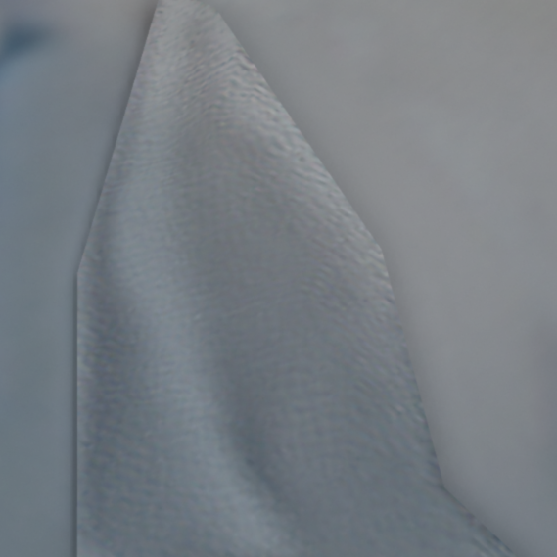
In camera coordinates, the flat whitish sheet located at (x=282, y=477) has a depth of 38.1 centimeters.
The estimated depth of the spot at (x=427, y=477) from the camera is 37.7 centimeters.
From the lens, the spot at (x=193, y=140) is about 43.4 centimeters away.
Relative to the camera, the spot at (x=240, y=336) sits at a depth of 40.0 centimeters.
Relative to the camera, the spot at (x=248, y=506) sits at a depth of 37.9 centimeters.
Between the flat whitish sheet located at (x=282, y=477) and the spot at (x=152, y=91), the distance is 10.1 centimeters.
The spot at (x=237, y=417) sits 39.0 centimeters from the camera.
